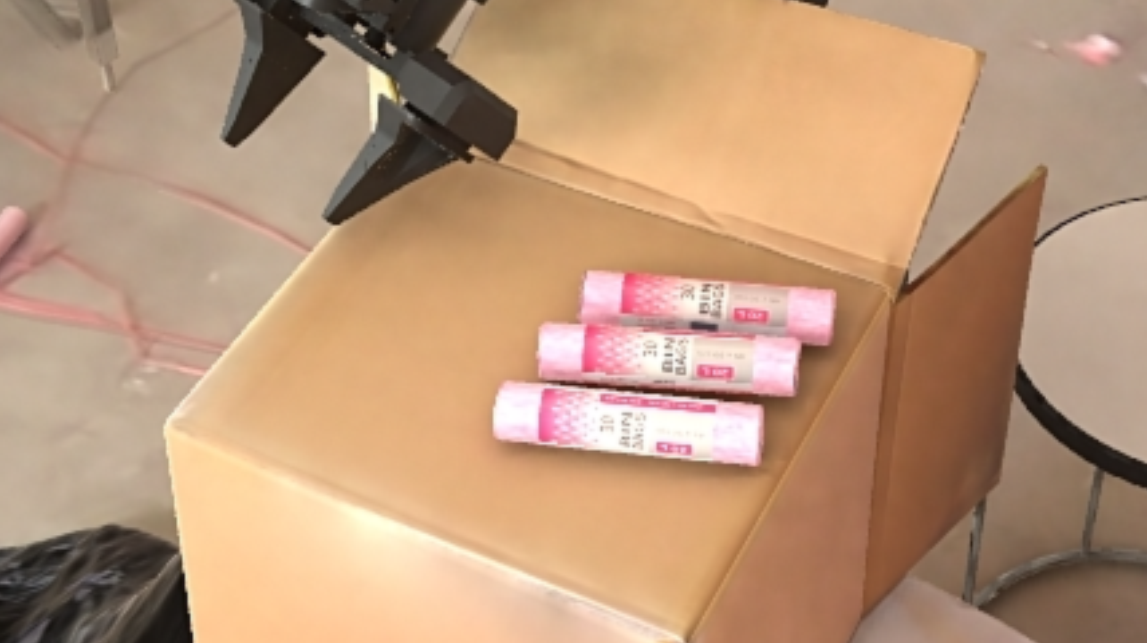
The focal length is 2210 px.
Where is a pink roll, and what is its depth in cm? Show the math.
Location: (687, 430)
Edges: (493, 409), (763, 436)
Size in pixels = √((763 − 493)² + (436 − 409)²) = 271 px
Physical size ≈ 12.4 cm
Depth = focal length × physical size ÷ size in pixels = 2210 × 12.4 ÷ 271 = 101.1 cm
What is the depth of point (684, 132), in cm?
116.2
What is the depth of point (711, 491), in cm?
100.3
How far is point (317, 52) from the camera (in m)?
1.196
